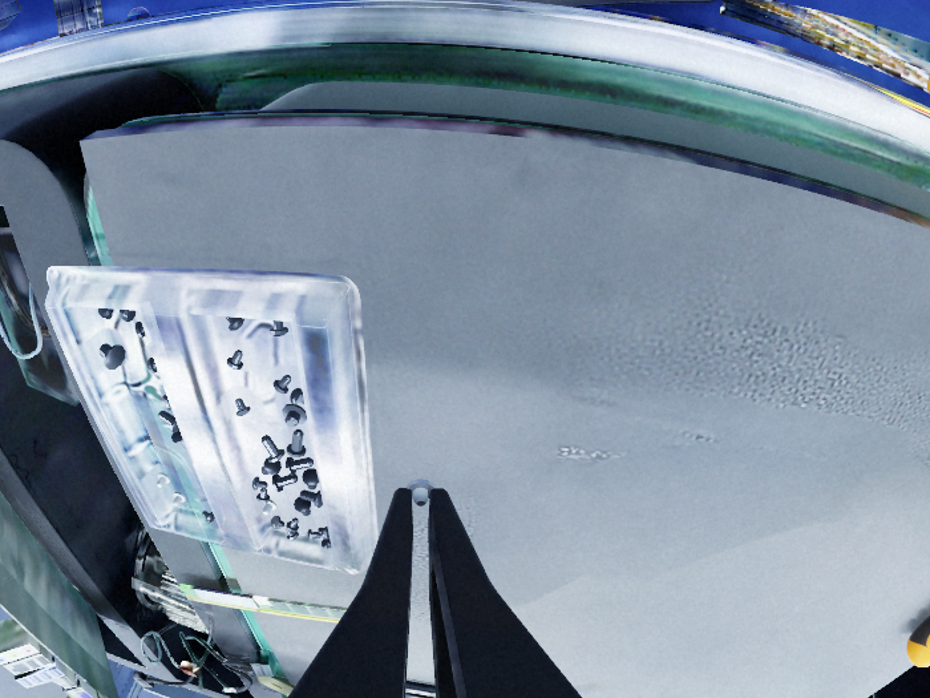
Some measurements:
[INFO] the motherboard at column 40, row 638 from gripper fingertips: 32.3 centimetres.
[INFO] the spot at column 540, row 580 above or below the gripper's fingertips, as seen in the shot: Below.
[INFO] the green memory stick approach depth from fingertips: 6.8 centimetres.
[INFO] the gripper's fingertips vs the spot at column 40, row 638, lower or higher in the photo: Higher.
